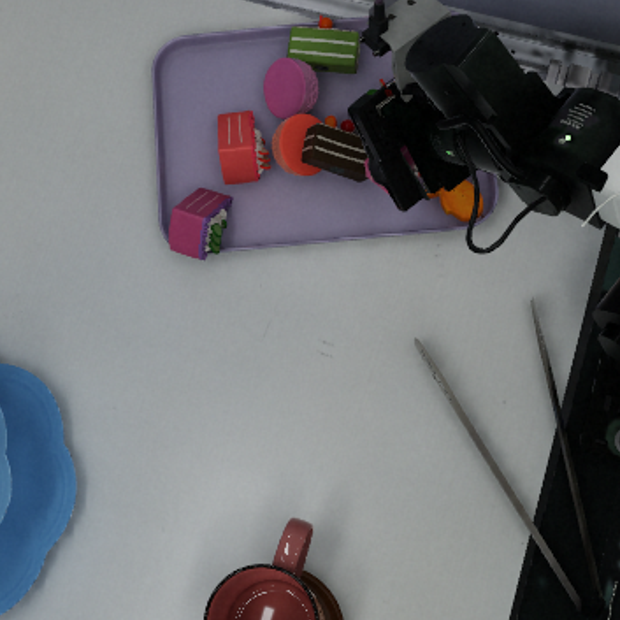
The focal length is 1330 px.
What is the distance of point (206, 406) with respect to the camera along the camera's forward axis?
3.900 feet

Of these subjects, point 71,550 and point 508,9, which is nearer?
point 71,550

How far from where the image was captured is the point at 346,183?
1.233 metres

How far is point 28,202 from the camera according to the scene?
1.249m

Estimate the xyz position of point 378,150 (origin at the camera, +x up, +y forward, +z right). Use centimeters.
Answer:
(12.5, 103.6, 5.4)

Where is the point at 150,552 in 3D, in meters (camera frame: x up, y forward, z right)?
(-0.209, 1.159, -0.139)

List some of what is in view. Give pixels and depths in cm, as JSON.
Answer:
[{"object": "purple cake wedge", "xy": [199, 208], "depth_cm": 118.7}, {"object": "coral red cake", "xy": [232, 136], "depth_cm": 121.6}, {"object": "green striped cake", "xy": [339, 51], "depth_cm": 123.6}, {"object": "pink purple cake", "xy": [285, 95], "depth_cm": 122.5}]

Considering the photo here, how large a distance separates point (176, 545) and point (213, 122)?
1.297 feet

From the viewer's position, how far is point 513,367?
3.879ft

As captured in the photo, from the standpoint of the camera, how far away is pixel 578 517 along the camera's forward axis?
1141 millimetres

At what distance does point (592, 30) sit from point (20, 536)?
2.396 feet

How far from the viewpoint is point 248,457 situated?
1.175m

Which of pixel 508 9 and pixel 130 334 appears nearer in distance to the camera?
pixel 130 334

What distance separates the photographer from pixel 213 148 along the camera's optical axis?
4.100ft

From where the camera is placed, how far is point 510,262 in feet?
3.961

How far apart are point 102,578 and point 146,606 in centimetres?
4.6

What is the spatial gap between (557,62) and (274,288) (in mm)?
351
